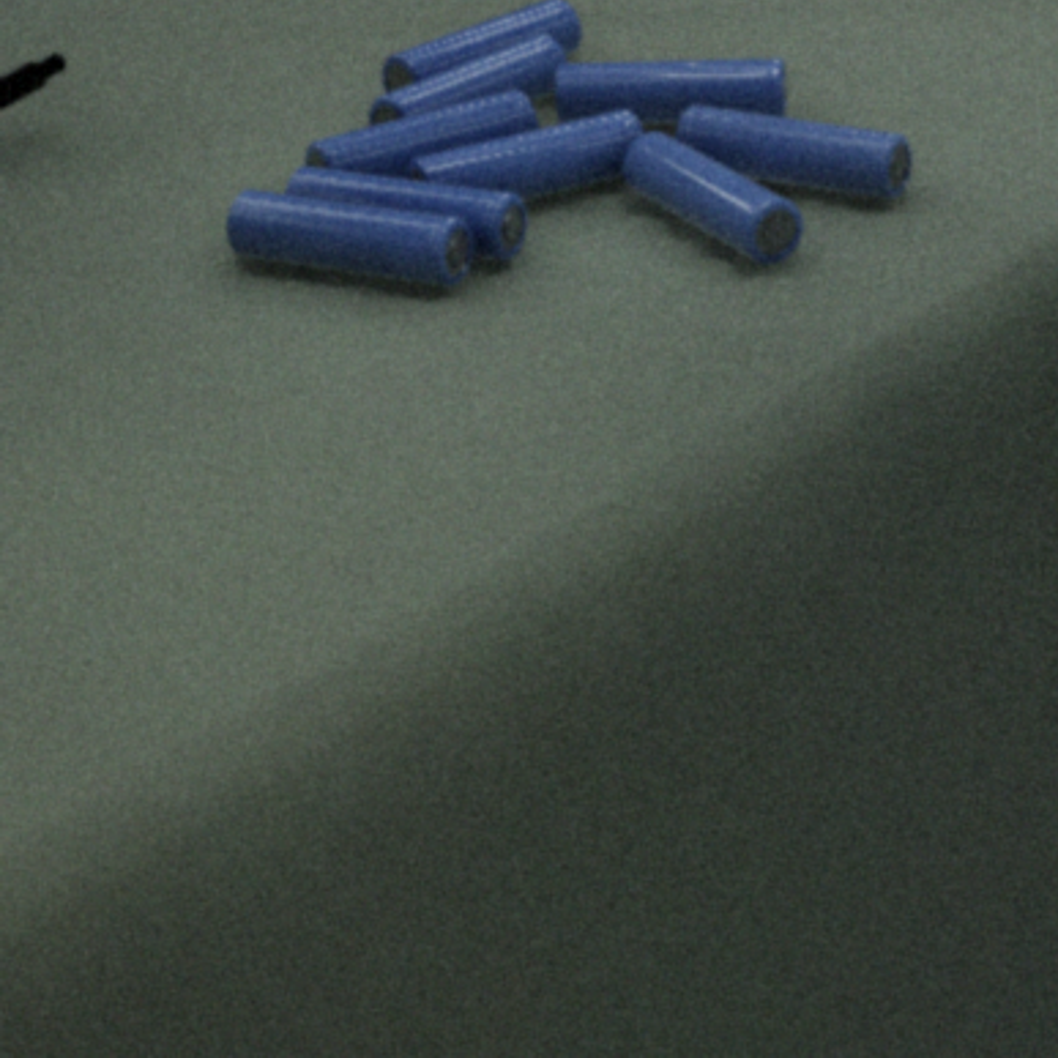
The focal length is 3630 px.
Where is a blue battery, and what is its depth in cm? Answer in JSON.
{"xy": [362, 250], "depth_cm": 93.8}
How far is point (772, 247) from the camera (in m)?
0.943
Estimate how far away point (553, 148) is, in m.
0.986
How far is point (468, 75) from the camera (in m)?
1.036
